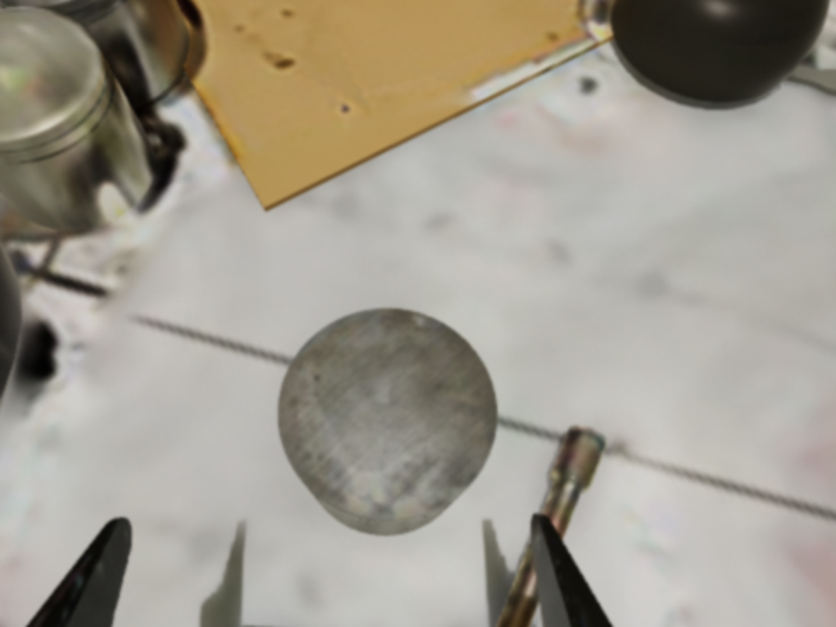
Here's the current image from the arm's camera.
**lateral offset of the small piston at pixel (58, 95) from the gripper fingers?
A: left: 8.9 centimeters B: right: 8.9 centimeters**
A

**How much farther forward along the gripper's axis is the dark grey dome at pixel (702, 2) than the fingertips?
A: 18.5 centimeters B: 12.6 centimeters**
A

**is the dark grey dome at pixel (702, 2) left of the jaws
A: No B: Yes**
A

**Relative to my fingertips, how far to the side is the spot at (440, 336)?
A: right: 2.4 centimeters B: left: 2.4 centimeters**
A

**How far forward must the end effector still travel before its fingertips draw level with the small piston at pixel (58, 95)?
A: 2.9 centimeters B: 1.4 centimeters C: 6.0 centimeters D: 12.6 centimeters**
D

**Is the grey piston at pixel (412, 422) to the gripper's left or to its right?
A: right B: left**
A

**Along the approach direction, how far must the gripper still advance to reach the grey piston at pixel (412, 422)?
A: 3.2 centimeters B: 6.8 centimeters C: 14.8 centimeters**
A

